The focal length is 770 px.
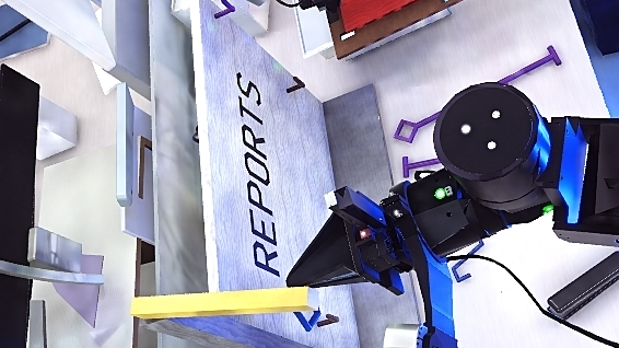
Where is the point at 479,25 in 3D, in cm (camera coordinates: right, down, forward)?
(24.5, -21.3, 110.3)

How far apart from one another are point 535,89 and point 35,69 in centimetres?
101.8

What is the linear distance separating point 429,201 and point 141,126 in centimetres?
75.8

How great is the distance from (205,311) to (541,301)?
1.619 feet

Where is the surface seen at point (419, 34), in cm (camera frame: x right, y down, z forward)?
(16.5, -20.9, 114.7)

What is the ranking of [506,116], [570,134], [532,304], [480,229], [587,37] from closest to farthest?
[506,116] → [570,134] → [480,229] → [532,304] → [587,37]

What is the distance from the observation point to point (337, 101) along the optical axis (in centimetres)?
116.3

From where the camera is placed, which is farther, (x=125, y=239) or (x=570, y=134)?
(x=125, y=239)

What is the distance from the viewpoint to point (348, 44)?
1.06m

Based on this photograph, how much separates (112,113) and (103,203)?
0.30 metres

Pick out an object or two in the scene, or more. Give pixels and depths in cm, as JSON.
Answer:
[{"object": "stapler", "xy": [575, 301], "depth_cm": 87.4}, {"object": "brown board", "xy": [383, 30], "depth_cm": 103.9}]

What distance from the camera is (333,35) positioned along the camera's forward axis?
3.540 ft

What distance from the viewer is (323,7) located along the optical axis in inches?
37.33

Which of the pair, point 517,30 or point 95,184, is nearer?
point 517,30

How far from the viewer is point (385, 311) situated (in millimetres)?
1007

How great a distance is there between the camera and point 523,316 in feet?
3.05

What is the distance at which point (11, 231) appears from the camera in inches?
41.07

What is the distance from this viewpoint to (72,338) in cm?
108.5
